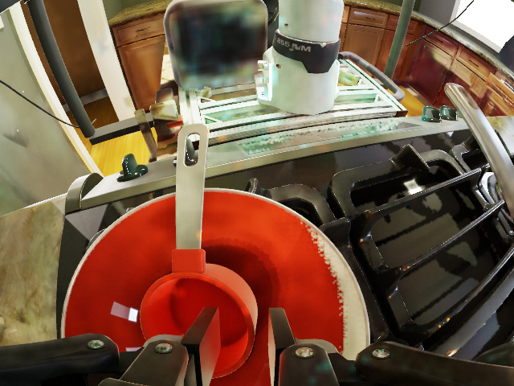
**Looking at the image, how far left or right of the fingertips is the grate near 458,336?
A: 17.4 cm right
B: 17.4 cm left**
A

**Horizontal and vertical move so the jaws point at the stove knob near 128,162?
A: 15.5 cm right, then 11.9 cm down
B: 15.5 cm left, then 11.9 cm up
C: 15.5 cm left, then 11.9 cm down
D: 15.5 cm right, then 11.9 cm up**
B

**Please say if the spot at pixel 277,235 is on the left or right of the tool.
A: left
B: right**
B

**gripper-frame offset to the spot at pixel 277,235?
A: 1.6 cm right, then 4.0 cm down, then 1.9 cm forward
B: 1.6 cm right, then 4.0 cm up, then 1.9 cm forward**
B

